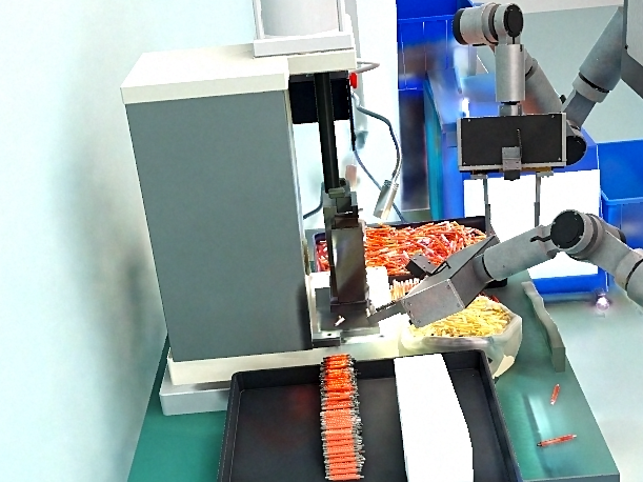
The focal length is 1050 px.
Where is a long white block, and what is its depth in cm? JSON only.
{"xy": [435, 437], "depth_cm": 117.6}
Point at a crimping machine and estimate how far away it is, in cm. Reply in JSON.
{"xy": [242, 124], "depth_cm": 127.6}
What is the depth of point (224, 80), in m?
1.250
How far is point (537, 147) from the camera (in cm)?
155.3
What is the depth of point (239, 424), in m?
1.343
